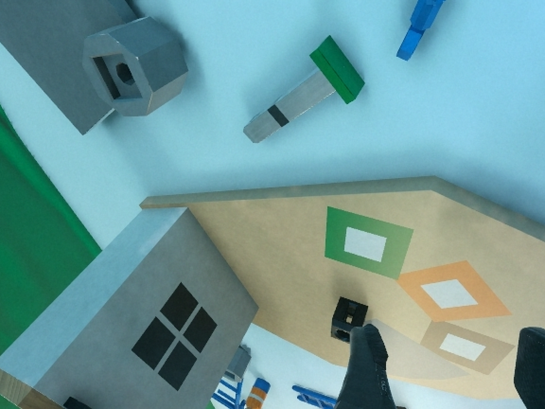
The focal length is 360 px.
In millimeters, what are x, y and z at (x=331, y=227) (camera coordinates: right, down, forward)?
(34, 13, 209)

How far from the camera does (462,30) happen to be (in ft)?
0.417

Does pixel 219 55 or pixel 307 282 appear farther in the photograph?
pixel 307 282

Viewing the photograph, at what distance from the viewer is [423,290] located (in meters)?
0.211

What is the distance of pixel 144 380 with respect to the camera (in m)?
0.228

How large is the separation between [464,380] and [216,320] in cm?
18.5

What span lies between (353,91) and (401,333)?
181mm

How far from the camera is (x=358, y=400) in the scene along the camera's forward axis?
7.5 centimetres

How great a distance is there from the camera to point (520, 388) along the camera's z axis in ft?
0.362

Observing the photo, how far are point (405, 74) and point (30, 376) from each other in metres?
0.228

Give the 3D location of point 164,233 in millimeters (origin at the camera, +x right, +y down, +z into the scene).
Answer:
(-73, 19, 245)

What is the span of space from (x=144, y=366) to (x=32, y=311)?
0.779 feet

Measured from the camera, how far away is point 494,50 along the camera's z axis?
0.416 feet

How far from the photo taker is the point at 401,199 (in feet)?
0.567

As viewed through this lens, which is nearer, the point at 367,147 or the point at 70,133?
the point at 367,147

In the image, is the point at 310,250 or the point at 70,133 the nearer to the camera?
the point at 310,250

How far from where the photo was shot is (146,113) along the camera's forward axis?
176 millimetres
